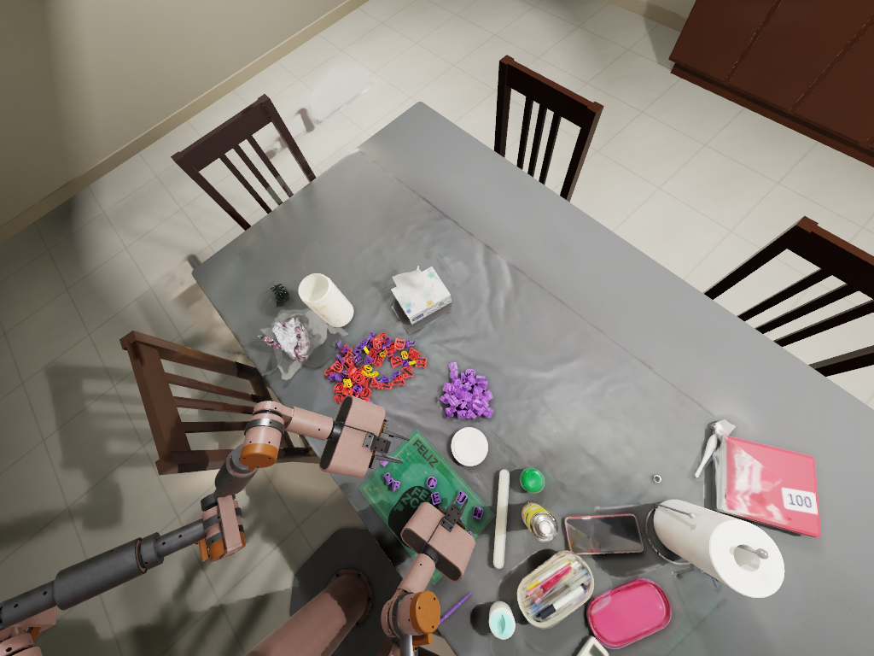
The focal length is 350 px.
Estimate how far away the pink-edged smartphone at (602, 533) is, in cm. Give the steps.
Actual size ≈ 17.2 cm
Opposite edges: (566, 536), (639, 532)
Size in pixels = √((639 − 566)² + (536 − 532)²) = 73 px
Distance from the camera = focal length × actual size ÷ size in pixels = 350 × 17.2 ÷ 73 = 82.5 cm
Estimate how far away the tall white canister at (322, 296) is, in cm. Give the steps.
Actual size ≈ 20.1 cm
Opposite edges: (304, 278), (348, 322)
Size in pixels = √((348 − 304)² + (322 − 278)²) = 62 px
Distance from the camera = focal length × actual size ÷ size in pixels = 350 × 20.1 ÷ 62 = 113.5 cm
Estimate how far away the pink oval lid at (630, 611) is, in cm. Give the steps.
Actual size ≈ 18.7 cm
Opposite edges: (591, 630), (665, 595)
Size in pixels = √((665 − 591)² + (630 − 595)²) = 82 px
Distance from the camera = focal length × actual size ÷ size in pixels = 350 × 18.7 ÷ 82 = 79.8 cm
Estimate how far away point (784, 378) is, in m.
0.925
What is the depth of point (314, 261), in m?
1.239
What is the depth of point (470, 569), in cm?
85.5
